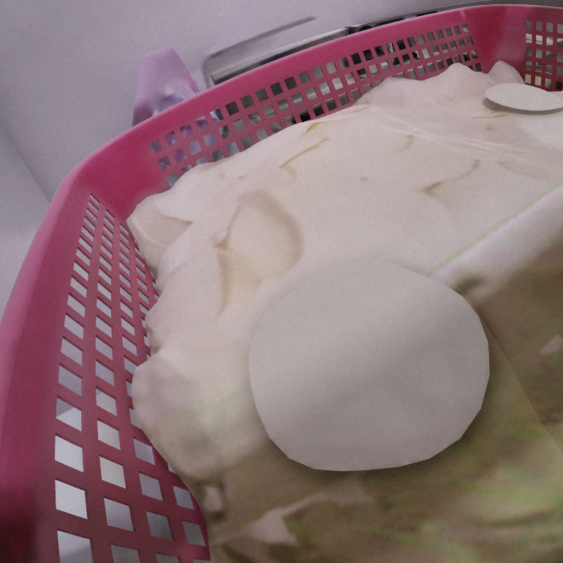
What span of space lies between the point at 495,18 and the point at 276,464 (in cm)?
37.3

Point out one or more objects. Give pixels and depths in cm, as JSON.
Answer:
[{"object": "single white slice", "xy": [314, 358], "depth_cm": 8.7}]

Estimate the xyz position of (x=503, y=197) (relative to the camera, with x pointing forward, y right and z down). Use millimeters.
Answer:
(110, 75, -28)

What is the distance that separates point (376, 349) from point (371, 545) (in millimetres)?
44

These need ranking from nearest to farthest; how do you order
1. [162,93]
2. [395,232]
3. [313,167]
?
[395,232]
[313,167]
[162,93]

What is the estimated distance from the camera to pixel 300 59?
22.7 centimetres

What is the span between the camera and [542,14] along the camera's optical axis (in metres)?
0.20

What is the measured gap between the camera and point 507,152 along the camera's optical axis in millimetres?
150

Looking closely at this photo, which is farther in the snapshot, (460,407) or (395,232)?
(395,232)

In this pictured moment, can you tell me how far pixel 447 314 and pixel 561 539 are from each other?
58 mm

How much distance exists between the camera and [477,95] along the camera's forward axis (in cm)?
25.0

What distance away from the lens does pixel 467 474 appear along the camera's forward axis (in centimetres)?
6.5

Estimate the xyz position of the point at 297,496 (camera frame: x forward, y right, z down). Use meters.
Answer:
(0.077, 0.004, 0.049)

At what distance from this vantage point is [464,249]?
0.10 metres

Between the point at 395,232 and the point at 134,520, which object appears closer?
the point at 134,520

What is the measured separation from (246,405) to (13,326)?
6.5cm

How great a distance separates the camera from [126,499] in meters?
0.07

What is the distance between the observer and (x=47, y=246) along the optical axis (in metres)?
0.11
